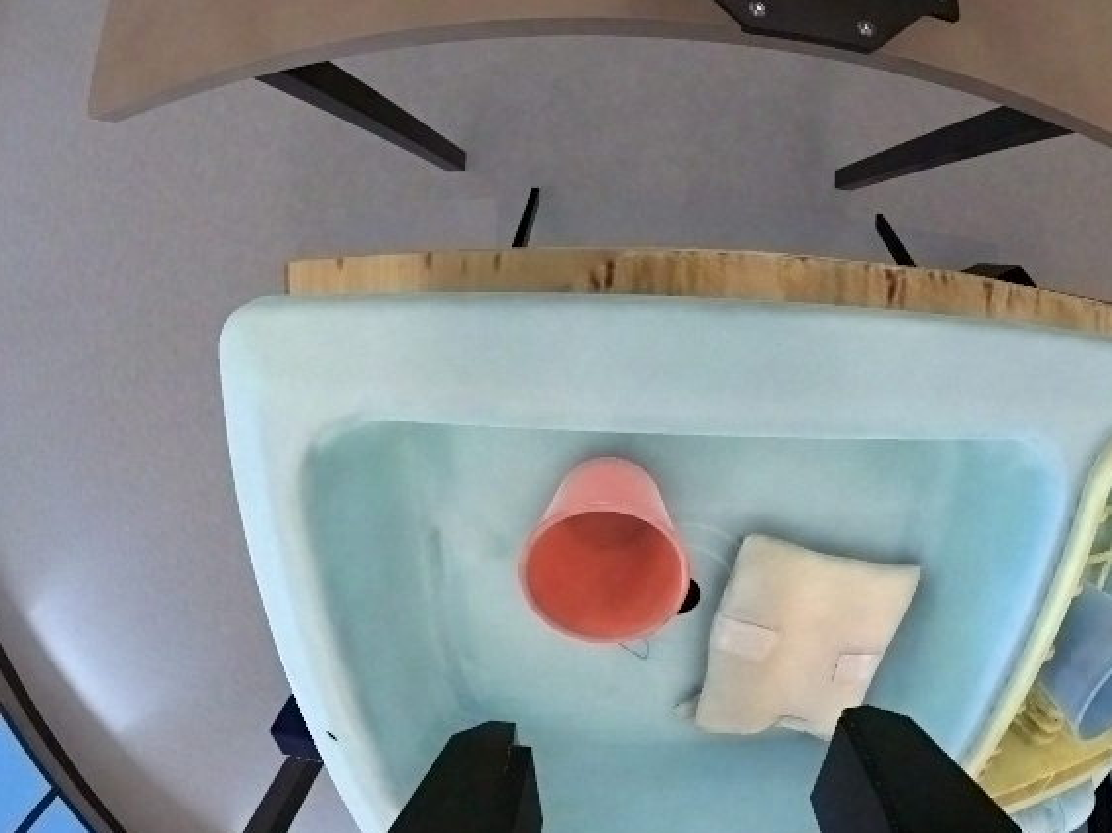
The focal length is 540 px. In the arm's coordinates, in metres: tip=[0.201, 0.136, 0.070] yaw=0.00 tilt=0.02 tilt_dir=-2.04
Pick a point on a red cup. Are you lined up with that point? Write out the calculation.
Red cup: pixel (624, 530)
Spot straight below the gripper: (656, 531)
Error right in the picture ≈ -0.010 m
Error up in the picture ≈ -0.004 m
Picture right, in the arm's axes = (cos(yaw), sin(yaw)) = (cos(0.00), sin(0.00)) = (1.000, 0.000)
Picture up, in the arm's axes = (-sin(yaw), cos(yaw)) = (0.000, 1.000)
Move = error right × picture right + error up × picture up = -0.010 × (1.000, 0.000) + (-0.004) × (0.000, 1.000) = (-0.010, -0.004) m
New position = tip + move = (0.201, 0.136) + (-0.010, -0.004) = (0.191, 0.132) m
Distance to move = √((-0.010)² + (-0.004)²) = 0.011 m
Lined up (within 0.02 m)? 0.011 < 0.02, so yes
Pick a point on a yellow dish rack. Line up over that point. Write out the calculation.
Yellow dish rack: pixel (1032, 765)
Spot straight below the gripper: (656, 531)
Error right in the picture ≈ 0.172 m
Error up in the picture ≈ -0.113 m
Picture right, in the arm's axes = (cos(yaw), sin(yaw)) = (cos(0.00), sin(0.00)) = (1.000, 0.000)
Picture up, in the arm's axes = (-sin(yaw), cos(yaw)) = (0.000, 1.000)
Move = error right × picture right + error up × picture up = 0.172 × (1.000, 0.000) + (-0.113) × (0.000, 1.000) = (0.172, -0.113) m
New position = tip + move = (0.201, 0.136) + (0.172, -0.113) = (0.373, 0.023) m
Distance to move = √(0.172² + (-0.113)²) = 0.206 m
Lined up already (within 0.02 m)? 0.206 ≥ 0.02, so no
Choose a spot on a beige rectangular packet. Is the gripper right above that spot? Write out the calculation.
Beige rectangular packet: pixel (775, 653)
Spot straight below the gripper: (656, 531)
Error right in the picture ≈ 0.043 m
Error up in the picture ≈ -0.047 m
Picture right, in the arm's axes = (cos(yaw), sin(yaw)) = (cos(0.00), sin(0.00)) = (1.000, 0.000)
Picture up, in the arm's axes = (-sin(yaw), cos(yaw)) = (0.000, 1.000)
Move = error right × picture right + error up × picture up = 0.043 × (1.000, 0.000) + (-0.047) × (0.000, 1.000) = (0.043, -0.047) m
New position = tip + move = (0.201, 0.136) + (0.043, -0.047) = (0.244, 0.089) m
Distance to move = √(0.043² + (-0.047)²) = 0.064 m
Lined up (within 0.02 m)? 0.064 ≥ 0.02, so no
